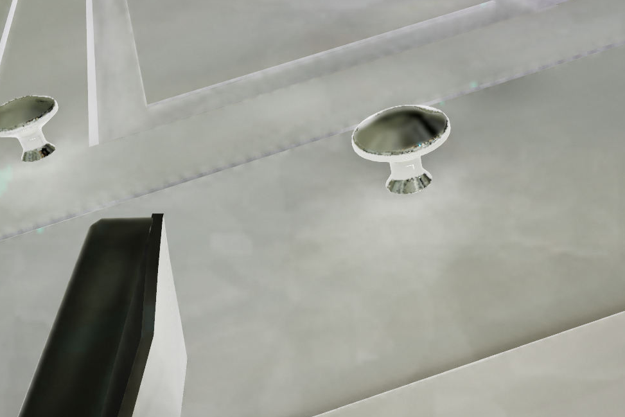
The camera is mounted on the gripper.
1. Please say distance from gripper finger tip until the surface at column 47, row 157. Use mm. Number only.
287
